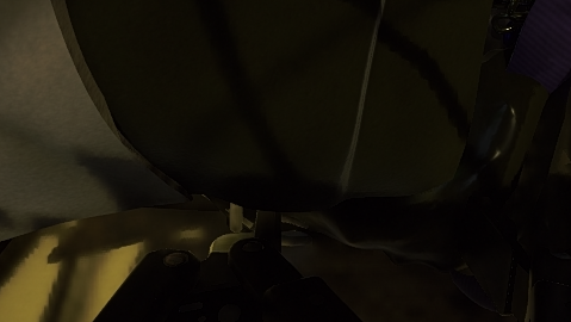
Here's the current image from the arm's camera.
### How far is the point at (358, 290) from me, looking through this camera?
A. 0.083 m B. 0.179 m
B

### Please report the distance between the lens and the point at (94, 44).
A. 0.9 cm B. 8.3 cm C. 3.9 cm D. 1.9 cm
B

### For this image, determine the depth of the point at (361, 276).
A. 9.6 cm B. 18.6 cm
B

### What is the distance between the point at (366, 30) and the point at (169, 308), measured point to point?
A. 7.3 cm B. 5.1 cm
A

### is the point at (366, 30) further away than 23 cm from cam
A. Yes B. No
B

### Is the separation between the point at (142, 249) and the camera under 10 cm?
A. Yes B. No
B

